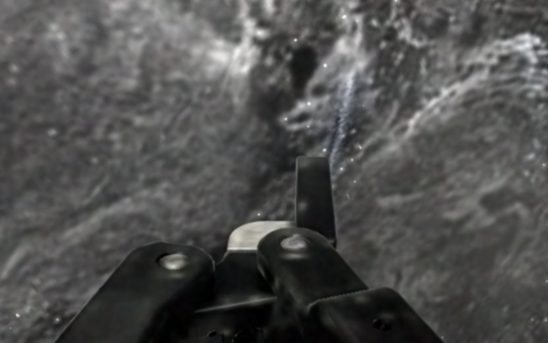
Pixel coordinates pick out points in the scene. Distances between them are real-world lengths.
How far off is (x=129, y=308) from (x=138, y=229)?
0.162m

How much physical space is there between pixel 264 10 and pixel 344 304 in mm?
168

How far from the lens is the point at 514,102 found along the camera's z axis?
284mm

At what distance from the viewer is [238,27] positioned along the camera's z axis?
249mm

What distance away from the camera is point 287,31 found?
0.831 feet

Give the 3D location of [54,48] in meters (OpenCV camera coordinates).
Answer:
(-0.068, -0.038, 0.238)

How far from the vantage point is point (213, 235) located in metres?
0.272

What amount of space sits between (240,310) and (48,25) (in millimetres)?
151

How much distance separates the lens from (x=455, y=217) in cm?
29.4

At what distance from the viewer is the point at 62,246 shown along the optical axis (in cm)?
26.0

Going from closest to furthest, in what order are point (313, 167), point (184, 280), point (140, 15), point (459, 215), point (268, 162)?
point (184, 280) < point (313, 167) < point (140, 15) < point (268, 162) < point (459, 215)

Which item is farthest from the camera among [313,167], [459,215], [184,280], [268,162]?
[459,215]

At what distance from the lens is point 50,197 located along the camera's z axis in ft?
0.830

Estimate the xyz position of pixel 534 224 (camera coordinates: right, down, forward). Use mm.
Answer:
(107, 22, 304)

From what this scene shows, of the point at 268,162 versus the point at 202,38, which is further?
the point at 268,162

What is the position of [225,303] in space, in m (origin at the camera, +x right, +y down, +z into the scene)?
(-0.007, 0.020, 0.115)

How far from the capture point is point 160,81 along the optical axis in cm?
24.9

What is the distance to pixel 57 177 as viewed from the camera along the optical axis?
251 millimetres

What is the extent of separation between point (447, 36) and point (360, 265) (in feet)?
0.304

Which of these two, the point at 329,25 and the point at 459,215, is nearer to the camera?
the point at 329,25

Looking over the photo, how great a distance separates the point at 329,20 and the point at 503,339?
0.525 ft

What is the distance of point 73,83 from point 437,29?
12.7 centimetres
